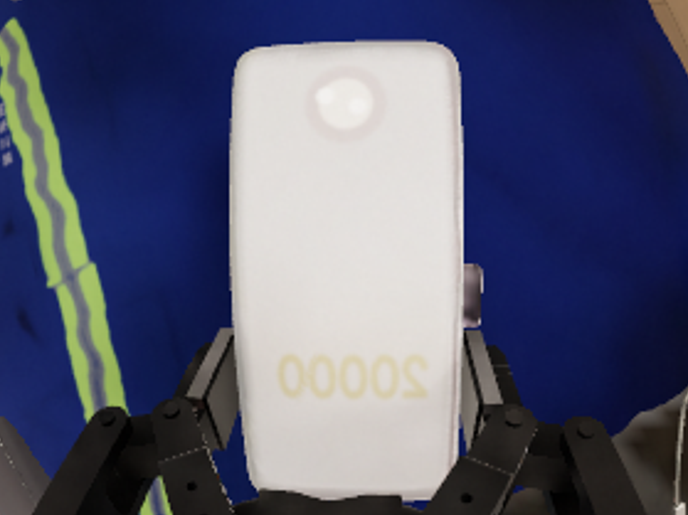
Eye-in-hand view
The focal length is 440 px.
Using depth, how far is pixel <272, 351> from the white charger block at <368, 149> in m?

0.067

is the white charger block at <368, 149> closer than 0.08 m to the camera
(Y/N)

N

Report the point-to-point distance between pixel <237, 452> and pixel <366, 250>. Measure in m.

0.253

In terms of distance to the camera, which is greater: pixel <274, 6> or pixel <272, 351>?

pixel <274, 6>

